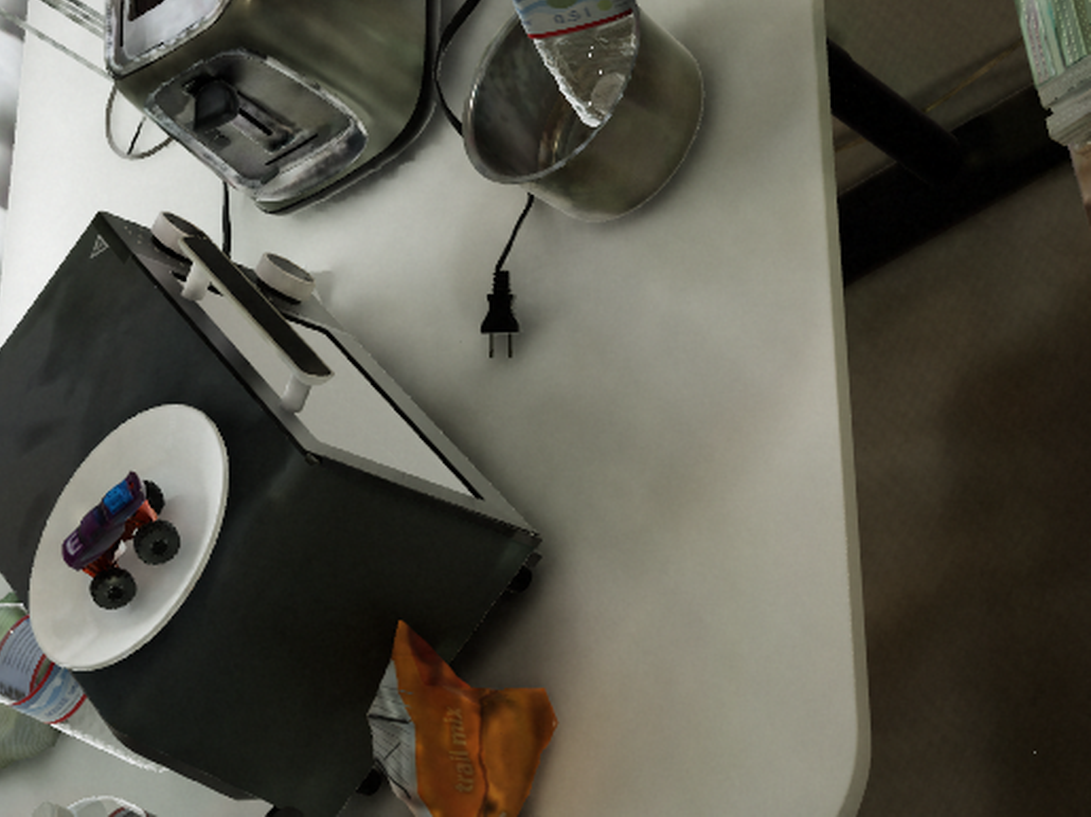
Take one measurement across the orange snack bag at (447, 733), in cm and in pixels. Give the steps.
Real size ≈ 10.7 cm
Edge pixels: (373, 703), (535, 770)
Size in the image = √((535 - 373)² + (770 - 703)²) = 175 px
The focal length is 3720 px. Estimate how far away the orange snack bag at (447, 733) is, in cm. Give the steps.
Depth = focal length · real size / size in the image = 3720 · 10.7 / 175 = 227.5 cm
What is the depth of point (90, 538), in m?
2.212
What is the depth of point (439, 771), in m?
2.191
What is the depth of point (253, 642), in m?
2.212
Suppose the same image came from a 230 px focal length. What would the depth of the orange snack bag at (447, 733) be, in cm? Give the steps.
Depth = focal length · real size / size in the image = 230 · 10.7 / 175 = 14.1 cm
